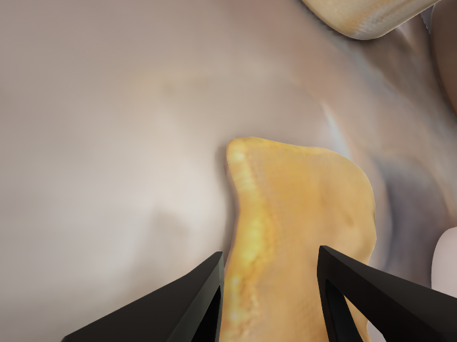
**Question:** How far does the hand need to go straight ahead to be even with the spot at (448, 60) in inches?
**Answer:** about 10.8 inches

**Question:** Would moving the gripper 2 inches in its pointing direction leave it still before the spot at (265, 284)? (Y/N)
**Answer:** N

**Question:** In the wrist cam view, is the spot at (448, 60) up or down from where the gripper points, and by how much in inches?
**Answer:** up by 2.9 inches

**Question:** How far past the fingertips, in the pointing direction, is the spot at (365, 25) in inches?
**Answer:** about 7.1 inches

**Question:** What is the lateral distance, with direction, from the gripper tips to the spot at (448, 60) in inches?
**Answer:** right by 8.2 inches

**Question:** Sideways move to line up with the spot at (365, 25), please. Give it in inches.
**Answer:** right by 3.2 inches

